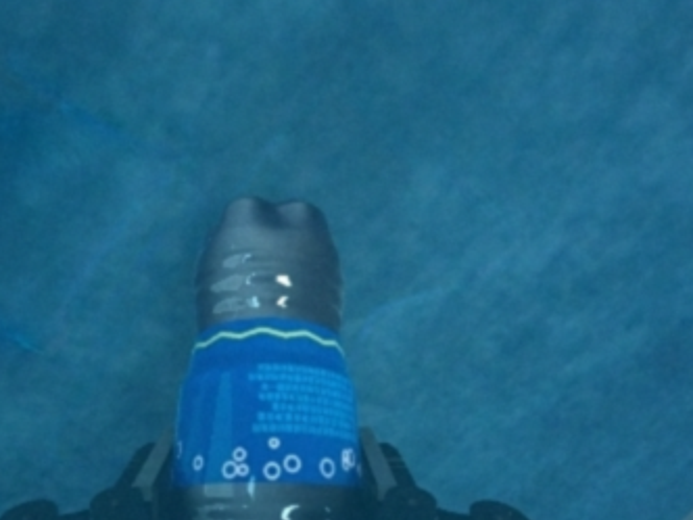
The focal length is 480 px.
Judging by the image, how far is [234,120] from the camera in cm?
21.8

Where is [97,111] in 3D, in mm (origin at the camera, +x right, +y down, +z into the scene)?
(-110, -65, 195)

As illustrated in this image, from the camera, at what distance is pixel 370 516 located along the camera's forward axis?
0.127 m

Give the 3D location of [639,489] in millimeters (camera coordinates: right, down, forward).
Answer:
(248, 198, 461)

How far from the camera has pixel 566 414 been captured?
0.386 metres

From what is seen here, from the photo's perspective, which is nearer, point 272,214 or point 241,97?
point 272,214

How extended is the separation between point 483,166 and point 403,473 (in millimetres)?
184

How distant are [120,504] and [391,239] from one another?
0.196 meters

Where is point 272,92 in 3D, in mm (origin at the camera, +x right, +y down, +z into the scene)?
(-36, -78, 219)

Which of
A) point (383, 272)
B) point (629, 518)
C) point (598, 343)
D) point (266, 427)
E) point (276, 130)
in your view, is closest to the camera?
point (266, 427)

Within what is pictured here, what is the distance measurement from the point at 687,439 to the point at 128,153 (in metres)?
0.494

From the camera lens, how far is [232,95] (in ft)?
0.699

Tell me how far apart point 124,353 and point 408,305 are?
16.6 centimetres

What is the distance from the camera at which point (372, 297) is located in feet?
0.935

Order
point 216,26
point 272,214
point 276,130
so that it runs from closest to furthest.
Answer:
point 272,214 < point 216,26 < point 276,130

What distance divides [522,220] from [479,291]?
0.161ft

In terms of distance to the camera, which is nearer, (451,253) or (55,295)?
(55,295)

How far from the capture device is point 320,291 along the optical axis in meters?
0.152

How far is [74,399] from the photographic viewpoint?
245 millimetres

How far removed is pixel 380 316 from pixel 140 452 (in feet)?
0.574

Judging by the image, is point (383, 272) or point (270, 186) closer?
point (270, 186)

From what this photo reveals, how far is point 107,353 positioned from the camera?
24.1 cm

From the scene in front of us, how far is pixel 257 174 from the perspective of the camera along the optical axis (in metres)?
0.232
